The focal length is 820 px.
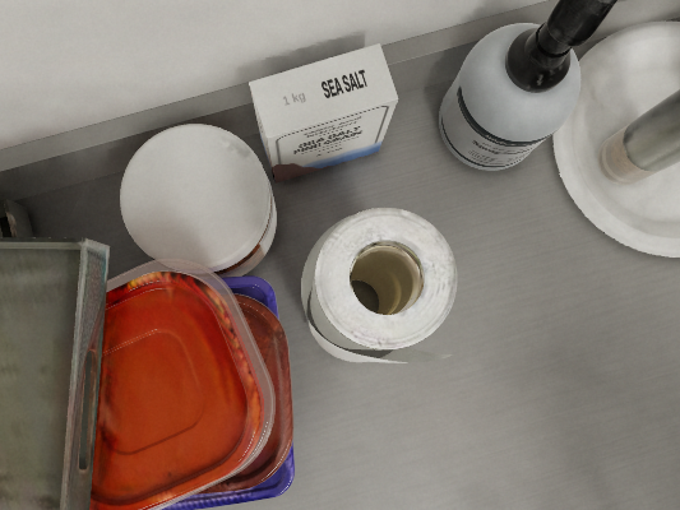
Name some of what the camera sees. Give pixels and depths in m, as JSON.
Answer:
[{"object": "white paper towel roll", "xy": [425, 284], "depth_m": 0.481}, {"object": "red lid container", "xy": [267, 429], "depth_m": 0.545}, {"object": "spray bottle", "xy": [486, 134], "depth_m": 0.666}, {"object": "white salt carton", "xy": [297, 109], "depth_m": 0.601}, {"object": "steel grinder", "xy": [615, 153], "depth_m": 0.732}]

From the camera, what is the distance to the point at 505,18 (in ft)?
2.26

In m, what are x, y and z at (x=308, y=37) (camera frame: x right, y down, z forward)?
(-0.024, -0.163, 0.615)

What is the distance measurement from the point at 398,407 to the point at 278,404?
13.7 centimetres

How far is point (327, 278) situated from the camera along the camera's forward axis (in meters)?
0.48

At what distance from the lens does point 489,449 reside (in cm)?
74.5

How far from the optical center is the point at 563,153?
0.76 meters

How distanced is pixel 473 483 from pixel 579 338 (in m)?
0.17

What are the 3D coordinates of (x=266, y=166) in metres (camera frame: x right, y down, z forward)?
(-0.069, -0.083, 0.765)

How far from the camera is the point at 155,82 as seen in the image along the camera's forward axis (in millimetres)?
613

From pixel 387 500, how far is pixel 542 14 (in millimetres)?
444

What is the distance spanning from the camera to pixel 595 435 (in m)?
0.75

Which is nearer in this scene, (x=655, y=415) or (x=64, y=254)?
(x=64, y=254)

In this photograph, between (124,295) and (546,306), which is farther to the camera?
(546,306)

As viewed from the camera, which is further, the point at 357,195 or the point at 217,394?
the point at 357,195

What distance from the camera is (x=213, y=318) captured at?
549mm

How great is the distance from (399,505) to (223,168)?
0.34 m

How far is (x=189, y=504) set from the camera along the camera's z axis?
2.119 ft
